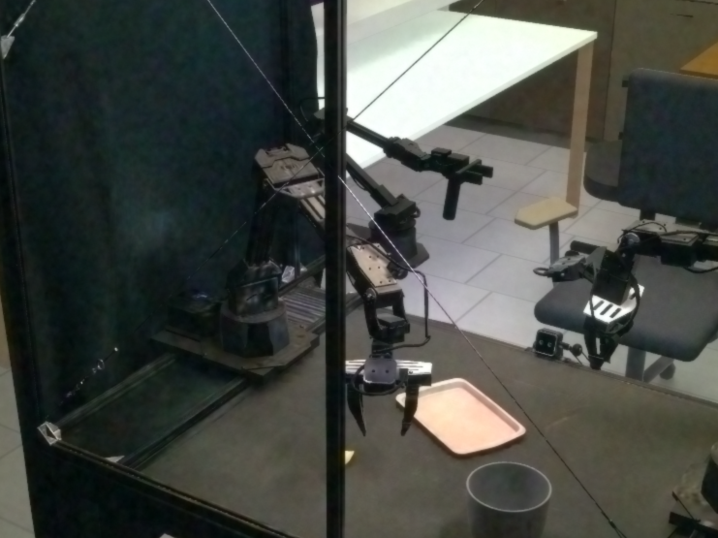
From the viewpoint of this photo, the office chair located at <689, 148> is 3.4 meters away.
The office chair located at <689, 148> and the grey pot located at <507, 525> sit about 2.0 meters from each other.
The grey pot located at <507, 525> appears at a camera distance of 1.7 meters.
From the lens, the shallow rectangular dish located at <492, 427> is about 2.1 meters away.
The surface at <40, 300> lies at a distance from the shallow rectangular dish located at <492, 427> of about 0.8 meters.
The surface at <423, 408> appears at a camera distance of 2.1 meters.
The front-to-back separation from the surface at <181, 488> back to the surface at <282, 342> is 0.3 meters.
